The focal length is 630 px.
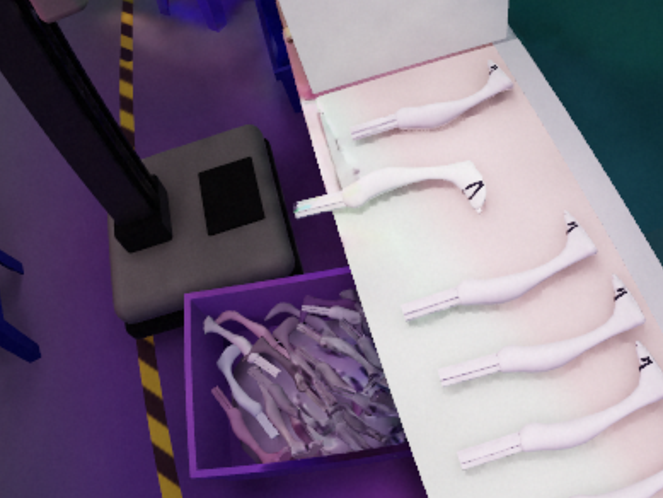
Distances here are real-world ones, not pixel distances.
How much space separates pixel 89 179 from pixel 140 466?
712 millimetres

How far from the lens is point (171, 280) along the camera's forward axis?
1.492m

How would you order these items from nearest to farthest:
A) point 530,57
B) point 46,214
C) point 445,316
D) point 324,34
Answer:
point 445,316 < point 324,34 < point 530,57 < point 46,214

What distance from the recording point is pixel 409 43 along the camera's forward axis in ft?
2.835

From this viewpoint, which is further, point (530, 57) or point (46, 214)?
point (46, 214)

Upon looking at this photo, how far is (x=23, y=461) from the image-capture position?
154.0 centimetres

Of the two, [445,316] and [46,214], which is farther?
[46,214]

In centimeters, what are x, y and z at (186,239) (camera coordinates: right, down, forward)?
(-36.0, -1.8, 154.0)

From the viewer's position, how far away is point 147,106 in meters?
2.080

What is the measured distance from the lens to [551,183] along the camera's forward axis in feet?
2.504

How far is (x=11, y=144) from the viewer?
2.128 m

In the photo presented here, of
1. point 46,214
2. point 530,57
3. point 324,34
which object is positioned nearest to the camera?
point 324,34

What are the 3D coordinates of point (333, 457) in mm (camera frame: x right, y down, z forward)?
(-5, 420, 1221)

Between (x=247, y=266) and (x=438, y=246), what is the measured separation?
796 millimetres

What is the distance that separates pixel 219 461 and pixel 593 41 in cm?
116.5

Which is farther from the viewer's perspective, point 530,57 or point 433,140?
point 530,57

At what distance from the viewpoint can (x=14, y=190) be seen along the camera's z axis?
6.601 feet

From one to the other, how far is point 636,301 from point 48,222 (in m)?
1.785

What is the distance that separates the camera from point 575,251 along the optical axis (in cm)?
67.6

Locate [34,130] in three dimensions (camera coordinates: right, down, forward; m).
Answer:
(-1.112, -0.399, 2.137)

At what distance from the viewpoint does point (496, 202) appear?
76.6 cm

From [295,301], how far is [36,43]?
0.821 meters

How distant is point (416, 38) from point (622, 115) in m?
0.319
